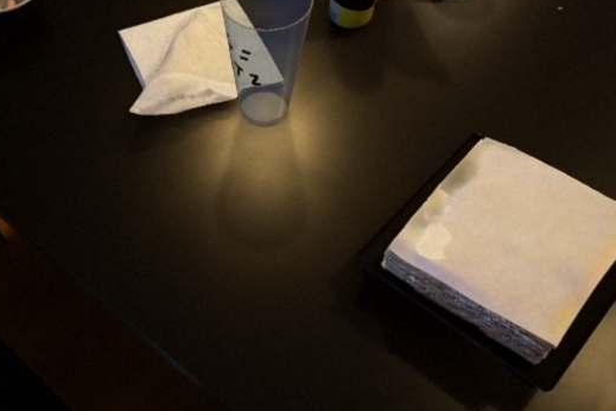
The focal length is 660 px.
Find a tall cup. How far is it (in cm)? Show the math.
Position in the image: (258, 42)
Endpoints: (226, 37), (300, 54)
Size in the image = sqrt((300 - 226)**2 + (54 - 37)**2) = 76 px
Actual size ~ 8.0 cm
Depth = focal length * actual size / size in the image = 660 * 8.0 / 76 = 69.5 cm
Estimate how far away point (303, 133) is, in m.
0.784
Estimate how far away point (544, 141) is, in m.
0.770
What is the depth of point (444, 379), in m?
0.625
